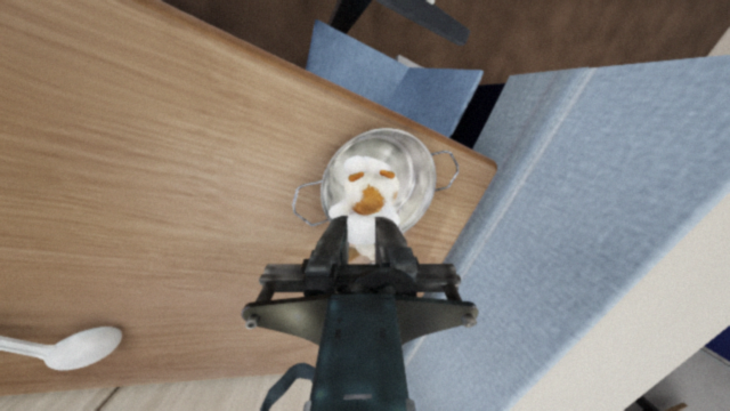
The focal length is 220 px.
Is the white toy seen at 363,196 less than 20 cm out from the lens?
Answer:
yes
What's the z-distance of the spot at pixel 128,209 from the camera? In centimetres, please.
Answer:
16.5
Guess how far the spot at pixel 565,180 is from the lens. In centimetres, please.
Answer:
18.9
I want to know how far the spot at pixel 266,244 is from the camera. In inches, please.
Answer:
8.2
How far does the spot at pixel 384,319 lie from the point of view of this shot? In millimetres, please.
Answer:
80
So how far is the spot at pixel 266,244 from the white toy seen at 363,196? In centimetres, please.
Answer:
12.8
